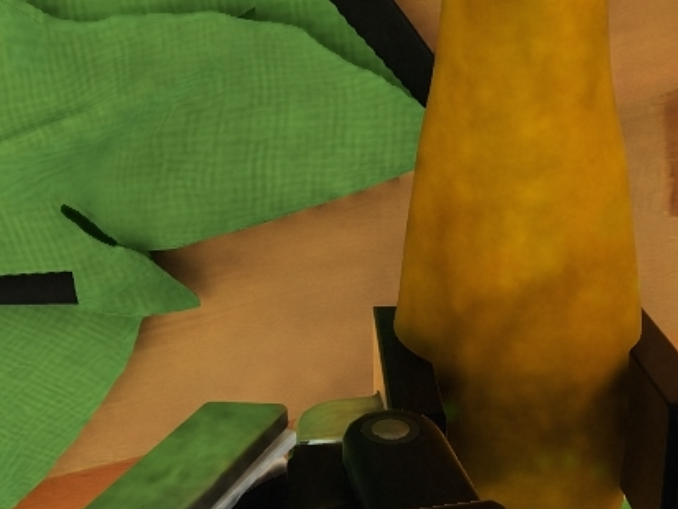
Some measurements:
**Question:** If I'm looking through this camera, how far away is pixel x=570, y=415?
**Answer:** Its depth is about 14.5 centimetres.

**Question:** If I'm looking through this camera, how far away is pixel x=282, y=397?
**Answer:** Its depth is about 23.8 centimetres.

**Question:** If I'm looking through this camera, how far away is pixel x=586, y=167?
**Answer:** Its depth is about 14.1 centimetres.

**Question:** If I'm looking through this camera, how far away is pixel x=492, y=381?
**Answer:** Its depth is about 14.3 centimetres.

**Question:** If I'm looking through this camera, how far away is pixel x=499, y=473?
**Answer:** Its depth is about 14.7 centimetres.

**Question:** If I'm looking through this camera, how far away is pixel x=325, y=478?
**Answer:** Its depth is about 12.5 centimetres.

